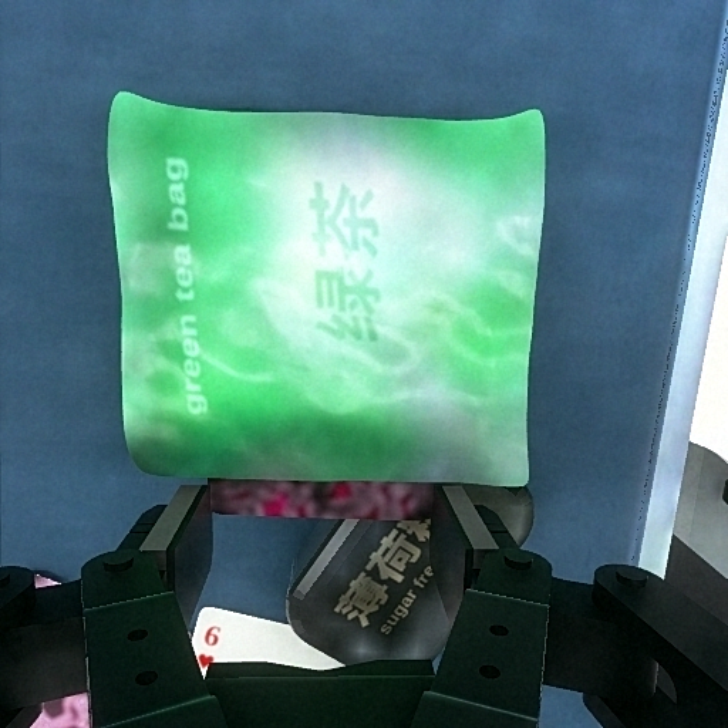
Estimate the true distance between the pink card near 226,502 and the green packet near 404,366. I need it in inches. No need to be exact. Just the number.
2

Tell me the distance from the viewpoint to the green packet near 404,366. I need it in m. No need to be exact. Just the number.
0.14

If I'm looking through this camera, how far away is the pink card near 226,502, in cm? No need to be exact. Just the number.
15

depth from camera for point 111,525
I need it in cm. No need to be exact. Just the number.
19

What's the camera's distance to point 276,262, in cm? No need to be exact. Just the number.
14

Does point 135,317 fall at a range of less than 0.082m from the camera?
No.

